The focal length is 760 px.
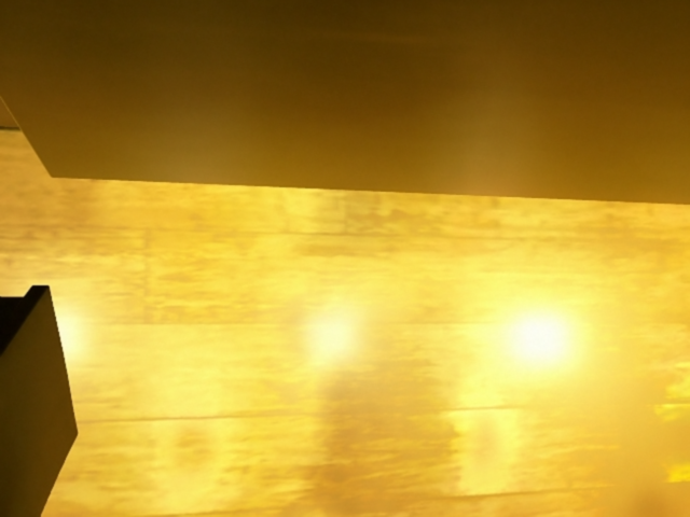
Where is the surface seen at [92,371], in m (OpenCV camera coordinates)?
(-0.354, 0.158, 1.066)

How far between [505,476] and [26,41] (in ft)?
4.00

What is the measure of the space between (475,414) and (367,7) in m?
1.18

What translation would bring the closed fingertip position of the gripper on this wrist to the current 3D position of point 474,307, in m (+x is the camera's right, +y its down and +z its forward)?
(0.200, 0.072, 1.116)

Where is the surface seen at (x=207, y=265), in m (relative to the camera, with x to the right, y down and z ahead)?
(-0.202, 0.010, 1.119)

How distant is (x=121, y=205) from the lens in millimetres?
1094

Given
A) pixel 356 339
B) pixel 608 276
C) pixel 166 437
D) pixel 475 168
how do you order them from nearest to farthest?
pixel 475 168
pixel 166 437
pixel 356 339
pixel 608 276

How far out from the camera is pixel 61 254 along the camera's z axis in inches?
42.07

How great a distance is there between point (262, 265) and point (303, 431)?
10.03 inches

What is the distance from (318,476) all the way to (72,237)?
0.50 m

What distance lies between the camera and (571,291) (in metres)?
1.27

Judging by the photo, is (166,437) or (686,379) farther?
(686,379)

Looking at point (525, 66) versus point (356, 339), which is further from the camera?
point (356, 339)

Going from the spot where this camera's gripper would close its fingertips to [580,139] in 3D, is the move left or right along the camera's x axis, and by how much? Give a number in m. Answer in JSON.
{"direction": "right", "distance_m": 0.032}

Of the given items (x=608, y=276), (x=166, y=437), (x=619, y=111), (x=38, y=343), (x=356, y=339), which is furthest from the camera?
(x=608, y=276)

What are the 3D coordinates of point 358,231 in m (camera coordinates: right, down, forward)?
(0.021, -0.043, 1.182)

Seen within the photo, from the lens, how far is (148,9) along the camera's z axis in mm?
77

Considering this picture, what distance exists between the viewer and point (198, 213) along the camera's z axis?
1122mm

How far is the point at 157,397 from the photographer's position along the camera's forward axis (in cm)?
108.6

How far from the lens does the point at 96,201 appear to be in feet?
3.56

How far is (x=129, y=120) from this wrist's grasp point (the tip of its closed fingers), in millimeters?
53

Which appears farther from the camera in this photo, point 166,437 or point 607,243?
point 607,243

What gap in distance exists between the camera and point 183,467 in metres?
1.09

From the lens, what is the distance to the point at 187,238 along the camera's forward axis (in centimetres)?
111.4

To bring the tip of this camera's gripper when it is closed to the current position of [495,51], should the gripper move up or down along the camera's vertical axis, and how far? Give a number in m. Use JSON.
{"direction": "up", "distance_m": 0.031}

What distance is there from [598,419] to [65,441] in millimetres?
1278

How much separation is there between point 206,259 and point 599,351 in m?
0.67
